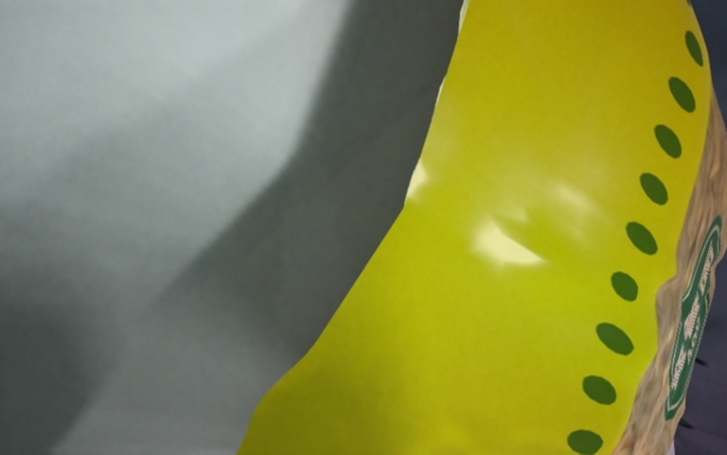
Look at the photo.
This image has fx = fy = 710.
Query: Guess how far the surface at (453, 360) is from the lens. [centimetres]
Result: 11.6 cm.
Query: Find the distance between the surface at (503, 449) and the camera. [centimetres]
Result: 12.3 cm.
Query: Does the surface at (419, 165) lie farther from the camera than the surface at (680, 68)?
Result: No.
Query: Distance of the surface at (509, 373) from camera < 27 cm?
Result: Yes.
